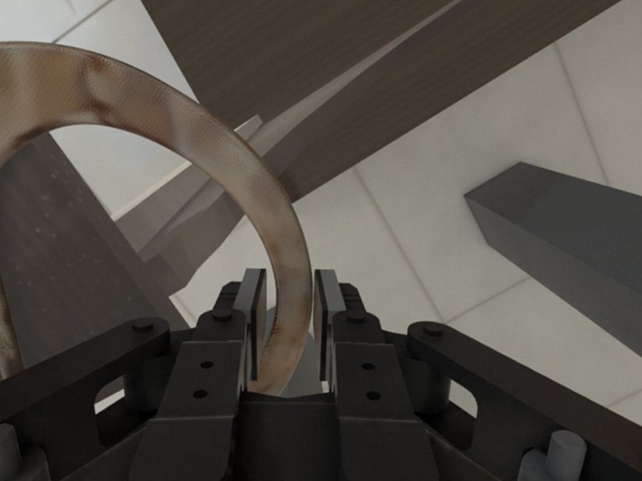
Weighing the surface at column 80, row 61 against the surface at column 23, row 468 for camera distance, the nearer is the surface at column 23, row 468.
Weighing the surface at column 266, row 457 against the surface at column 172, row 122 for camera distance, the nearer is the surface at column 266, row 457.
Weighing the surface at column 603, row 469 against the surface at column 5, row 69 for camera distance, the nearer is the surface at column 603, row 469.
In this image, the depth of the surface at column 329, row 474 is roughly 65 mm.
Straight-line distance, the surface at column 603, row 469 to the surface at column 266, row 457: 54 mm.
